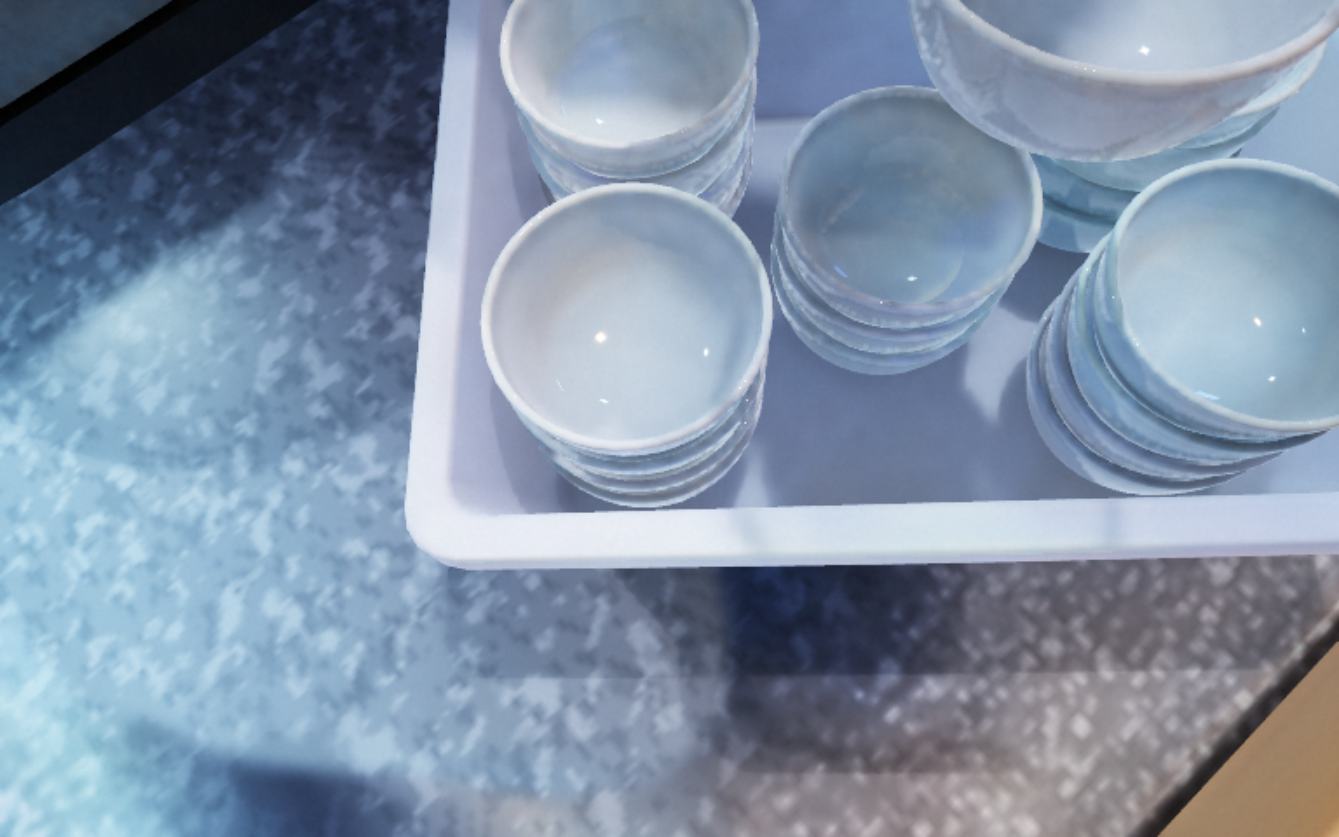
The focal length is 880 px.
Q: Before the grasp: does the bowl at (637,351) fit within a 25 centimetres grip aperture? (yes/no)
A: Yes.
